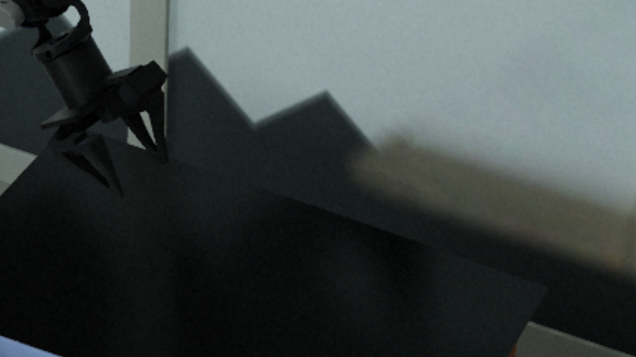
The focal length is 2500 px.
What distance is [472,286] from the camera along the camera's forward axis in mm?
3127

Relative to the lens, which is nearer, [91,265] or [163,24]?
[91,265]

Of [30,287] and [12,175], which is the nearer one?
[30,287]

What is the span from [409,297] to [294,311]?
0.15m

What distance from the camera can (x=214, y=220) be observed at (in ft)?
10.49

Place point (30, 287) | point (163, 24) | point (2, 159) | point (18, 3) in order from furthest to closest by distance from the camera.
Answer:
1. point (2, 159)
2. point (163, 24)
3. point (30, 287)
4. point (18, 3)

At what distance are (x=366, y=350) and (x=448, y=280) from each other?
17.1cm

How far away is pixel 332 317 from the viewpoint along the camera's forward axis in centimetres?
306.6

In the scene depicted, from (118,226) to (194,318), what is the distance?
0.645ft

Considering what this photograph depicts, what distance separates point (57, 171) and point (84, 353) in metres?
0.35

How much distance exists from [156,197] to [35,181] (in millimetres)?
159

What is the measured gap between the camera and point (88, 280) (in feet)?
10.15

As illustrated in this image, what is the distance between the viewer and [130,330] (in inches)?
119.17

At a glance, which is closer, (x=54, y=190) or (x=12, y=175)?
(x=54, y=190)

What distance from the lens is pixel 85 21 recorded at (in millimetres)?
2458

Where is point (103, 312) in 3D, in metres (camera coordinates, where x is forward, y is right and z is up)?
(3.049, -0.261, -0.163)

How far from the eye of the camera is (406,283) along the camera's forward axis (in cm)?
312.4

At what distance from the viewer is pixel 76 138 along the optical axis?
2469 millimetres

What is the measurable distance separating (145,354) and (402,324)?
1.044ft

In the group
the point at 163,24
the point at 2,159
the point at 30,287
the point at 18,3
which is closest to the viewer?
the point at 18,3

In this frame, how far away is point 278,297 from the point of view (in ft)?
10.13

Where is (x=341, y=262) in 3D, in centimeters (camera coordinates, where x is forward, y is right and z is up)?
(314.8, 2.9, -10.5)

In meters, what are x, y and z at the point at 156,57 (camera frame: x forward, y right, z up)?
(3.640, -0.236, 0.176)
